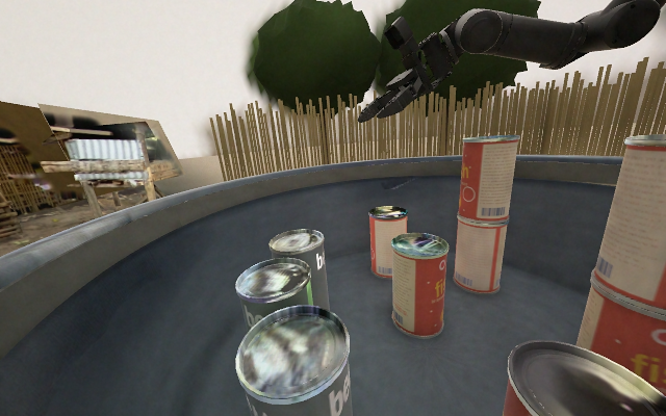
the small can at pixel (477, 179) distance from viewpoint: 25 centimeters
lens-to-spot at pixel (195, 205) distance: 26 centimeters
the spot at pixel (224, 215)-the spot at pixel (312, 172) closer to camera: The spot at pixel (224, 215)
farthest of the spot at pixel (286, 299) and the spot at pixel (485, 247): The spot at pixel (485, 247)
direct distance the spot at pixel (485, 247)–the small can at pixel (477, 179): 8 centimeters
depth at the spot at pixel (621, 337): 14 centimeters
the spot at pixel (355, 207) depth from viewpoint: 41 centimeters
